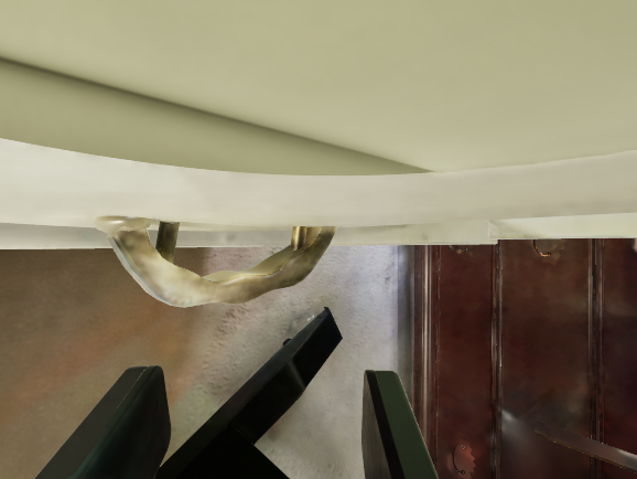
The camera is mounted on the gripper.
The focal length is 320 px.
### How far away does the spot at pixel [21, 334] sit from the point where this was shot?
Looks like 43.0 cm.

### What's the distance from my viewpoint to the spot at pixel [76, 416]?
It's 47.1 cm away.

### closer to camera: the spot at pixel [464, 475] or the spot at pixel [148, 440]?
The spot at pixel [148, 440], by the look of it.

